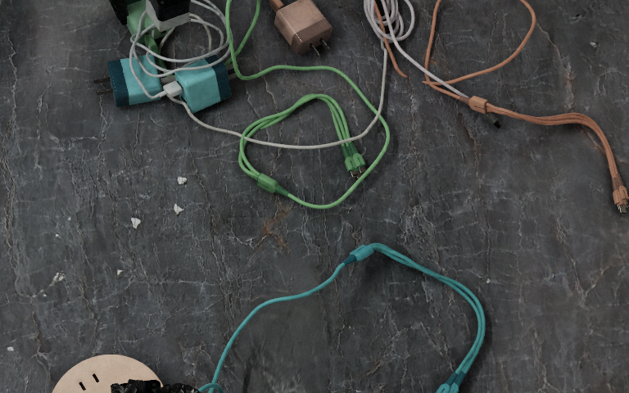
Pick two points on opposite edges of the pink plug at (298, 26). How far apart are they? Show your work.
Actual size ≈ 4.4 cm
Opposite edges: (284, 37), (319, 11)
Size in the image = √((319 - 284)² + (37 - 11)²) = 44 px
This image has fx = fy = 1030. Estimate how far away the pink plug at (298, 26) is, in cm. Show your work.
Depth = focal length · actual size / size in the image = 1030 · 4.4 / 44 = 103.0 cm
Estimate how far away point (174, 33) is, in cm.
103.7
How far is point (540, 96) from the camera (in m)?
1.07
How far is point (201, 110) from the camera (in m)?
1.01
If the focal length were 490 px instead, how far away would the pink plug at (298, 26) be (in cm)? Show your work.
Depth = focal length · actual size / size in the image = 490 · 4.4 / 44 = 49.0 cm
